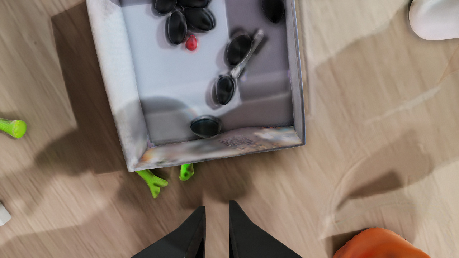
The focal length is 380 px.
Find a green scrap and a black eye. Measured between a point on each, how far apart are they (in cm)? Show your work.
Green scrap: at (186, 175), depth ≈ 17.5 cm
Black eye: at (233, 55), depth ≈ 15.9 cm
Gap in the image plane ≈ 5.6 cm
Depth gap = 17.5 - 15.9 = 1.6 cm
Straight-line distance = sqrt(gap in the image plane^2 + depth gap^2) = sqrt(5.6^2 + 1.6^2) = 5.8 cm
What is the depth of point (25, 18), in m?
0.161
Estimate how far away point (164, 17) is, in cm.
15.9
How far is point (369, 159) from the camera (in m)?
0.179
